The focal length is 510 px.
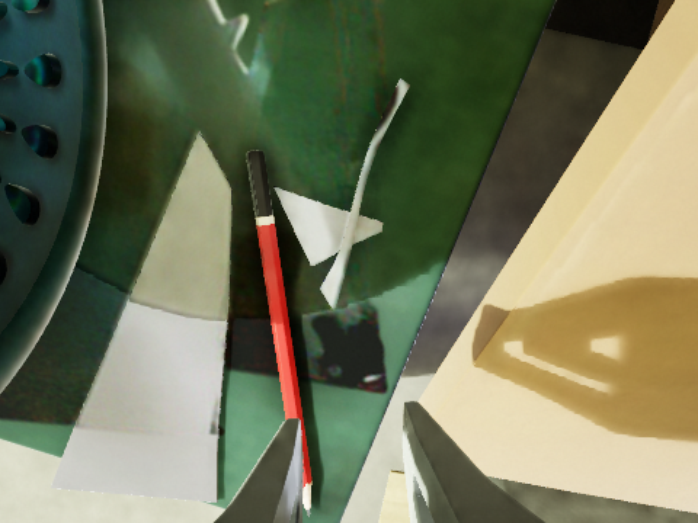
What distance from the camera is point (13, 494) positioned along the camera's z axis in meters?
0.403

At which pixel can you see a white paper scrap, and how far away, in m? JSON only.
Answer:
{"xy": [320, 220], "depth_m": 0.196}

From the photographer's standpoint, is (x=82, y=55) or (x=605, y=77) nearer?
(x=82, y=55)

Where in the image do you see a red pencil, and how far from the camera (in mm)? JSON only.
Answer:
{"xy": [282, 347], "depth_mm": 201}

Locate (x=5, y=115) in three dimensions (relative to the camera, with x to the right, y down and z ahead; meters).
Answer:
(-0.088, -0.037, 0.133)

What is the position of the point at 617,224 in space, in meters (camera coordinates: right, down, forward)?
(0.061, -0.008, 0.114)

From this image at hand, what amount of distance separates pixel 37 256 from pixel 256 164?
76mm

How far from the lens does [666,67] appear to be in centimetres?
9.4

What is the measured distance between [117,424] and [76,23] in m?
0.150

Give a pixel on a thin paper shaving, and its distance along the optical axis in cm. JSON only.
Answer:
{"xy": [336, 273], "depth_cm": 19.8}

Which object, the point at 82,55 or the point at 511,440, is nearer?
the point at 82,55

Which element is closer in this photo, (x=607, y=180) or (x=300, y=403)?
(x=607, y=180)

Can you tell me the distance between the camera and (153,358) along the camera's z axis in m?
0.206

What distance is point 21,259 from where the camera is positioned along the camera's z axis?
148mm

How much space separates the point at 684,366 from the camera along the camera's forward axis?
0.146 metres

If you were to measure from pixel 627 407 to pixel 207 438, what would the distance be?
15.9 centimetres

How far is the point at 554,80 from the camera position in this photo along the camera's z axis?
0.348 metres

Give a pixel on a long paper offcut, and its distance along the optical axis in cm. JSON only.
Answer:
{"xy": [124, 435], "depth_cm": 21.2}

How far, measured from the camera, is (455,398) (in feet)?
0.566

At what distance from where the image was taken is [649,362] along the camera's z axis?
146 mm
